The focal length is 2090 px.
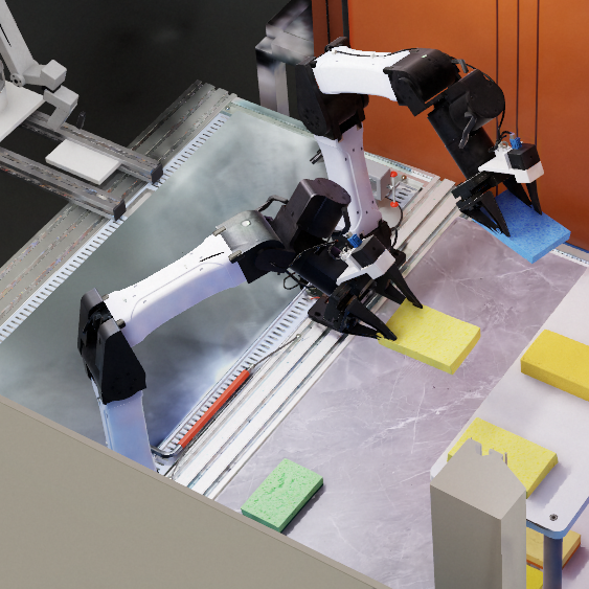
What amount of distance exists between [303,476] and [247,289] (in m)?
0.434

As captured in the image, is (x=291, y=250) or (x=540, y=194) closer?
(x=291, y=250)

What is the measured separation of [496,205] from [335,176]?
0.385m

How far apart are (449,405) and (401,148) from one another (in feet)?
1.890

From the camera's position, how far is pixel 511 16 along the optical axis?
10.731 ft

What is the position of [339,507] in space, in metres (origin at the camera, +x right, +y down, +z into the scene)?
(0.067, 0.317, 3.102)

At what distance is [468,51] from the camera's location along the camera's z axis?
337.8 cm

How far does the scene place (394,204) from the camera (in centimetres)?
349.7

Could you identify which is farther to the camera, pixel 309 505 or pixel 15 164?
pixel 15 164

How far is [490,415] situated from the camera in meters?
2.751

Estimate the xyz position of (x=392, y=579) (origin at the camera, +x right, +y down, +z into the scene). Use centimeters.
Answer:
(14.1, 40.9, 300.3)

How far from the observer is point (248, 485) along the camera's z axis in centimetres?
314.3

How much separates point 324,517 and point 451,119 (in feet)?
2.061

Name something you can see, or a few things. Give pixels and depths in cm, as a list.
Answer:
- yellow cleaning sponge (439, 352): 273.9 cm
- green cleaning sponge (282, 506): 308.5 cm
- blue cleaning sponge (521, 221): 294.4 cm

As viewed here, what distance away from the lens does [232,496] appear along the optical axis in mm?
3130

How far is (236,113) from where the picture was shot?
376.1 centimetres

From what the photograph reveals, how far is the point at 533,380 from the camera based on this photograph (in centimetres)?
279.1
